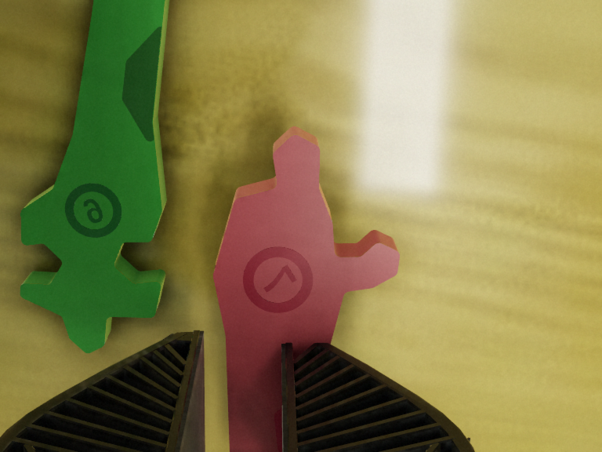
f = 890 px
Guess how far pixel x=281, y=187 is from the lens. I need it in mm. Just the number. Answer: 138
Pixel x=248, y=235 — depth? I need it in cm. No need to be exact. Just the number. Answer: 14
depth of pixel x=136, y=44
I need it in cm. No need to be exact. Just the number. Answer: 17
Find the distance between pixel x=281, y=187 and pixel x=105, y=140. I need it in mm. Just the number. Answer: 49
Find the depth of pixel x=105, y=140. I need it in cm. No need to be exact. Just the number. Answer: 17
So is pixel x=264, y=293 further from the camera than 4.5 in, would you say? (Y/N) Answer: Y.
